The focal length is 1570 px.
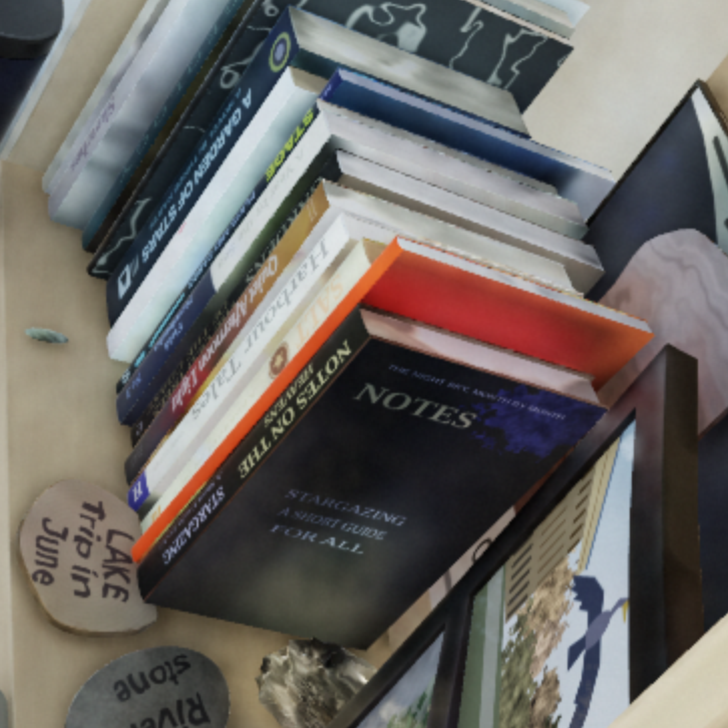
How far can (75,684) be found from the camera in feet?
2.284

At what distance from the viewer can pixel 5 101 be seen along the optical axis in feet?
2.574

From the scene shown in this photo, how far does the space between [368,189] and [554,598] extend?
22.7cm

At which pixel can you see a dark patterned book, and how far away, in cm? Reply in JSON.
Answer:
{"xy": [512, 61], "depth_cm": 83.7}

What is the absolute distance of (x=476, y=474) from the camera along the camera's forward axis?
28.25 inches

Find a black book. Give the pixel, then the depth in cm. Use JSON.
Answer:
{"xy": [406, 416], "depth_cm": 67.8}

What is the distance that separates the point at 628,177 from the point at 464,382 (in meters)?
0.167

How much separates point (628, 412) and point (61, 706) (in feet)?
0.924

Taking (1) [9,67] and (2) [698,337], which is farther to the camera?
(1) [9,67]

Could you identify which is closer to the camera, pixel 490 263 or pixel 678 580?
pixel 678 580

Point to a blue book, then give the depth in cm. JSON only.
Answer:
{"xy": [434, 123], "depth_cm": 76.1}

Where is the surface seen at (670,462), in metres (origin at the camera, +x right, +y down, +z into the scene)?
(0.101, 0.032, 0.527)

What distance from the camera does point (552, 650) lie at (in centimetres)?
54.1

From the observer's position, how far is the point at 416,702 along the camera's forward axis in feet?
2.102

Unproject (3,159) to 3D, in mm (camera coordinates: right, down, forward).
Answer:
(-217, -123, 929)

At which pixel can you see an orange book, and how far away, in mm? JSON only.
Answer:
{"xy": [560, 319], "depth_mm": 683}

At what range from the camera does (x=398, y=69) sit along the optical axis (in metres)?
0.800

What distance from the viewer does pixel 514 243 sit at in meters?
0.746

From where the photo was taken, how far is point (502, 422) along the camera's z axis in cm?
69.4

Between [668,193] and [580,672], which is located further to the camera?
[668,193]

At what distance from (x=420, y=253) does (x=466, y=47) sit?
0.224 meters
